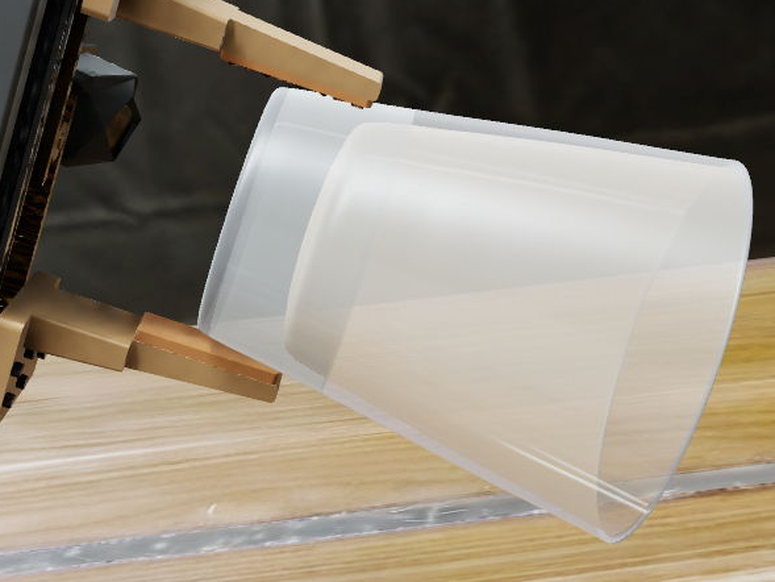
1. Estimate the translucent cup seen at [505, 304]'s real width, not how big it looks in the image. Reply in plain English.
Width-wise, the translucent cup seen at [505, 304] comes in at 2.9 in.
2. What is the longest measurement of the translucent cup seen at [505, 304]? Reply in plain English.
Taking its longest dimension, the translucent cup seen at [505, 304] measures about 4.2 in.
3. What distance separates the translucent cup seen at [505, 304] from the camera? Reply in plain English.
The translucent cup seen at [505, 304] lies at roughly 12.8 in from the camera.
